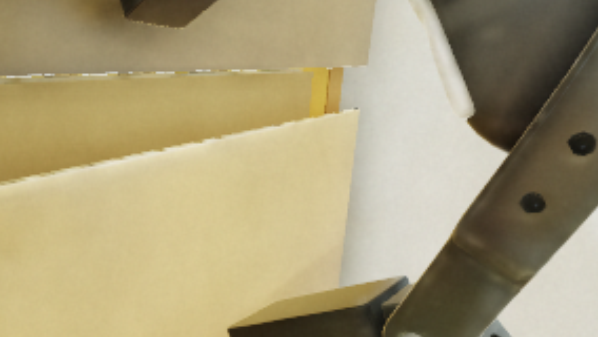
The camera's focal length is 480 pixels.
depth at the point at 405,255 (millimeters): 367
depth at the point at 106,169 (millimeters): 128
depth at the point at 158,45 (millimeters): 138
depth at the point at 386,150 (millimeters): 360
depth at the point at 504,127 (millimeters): 74
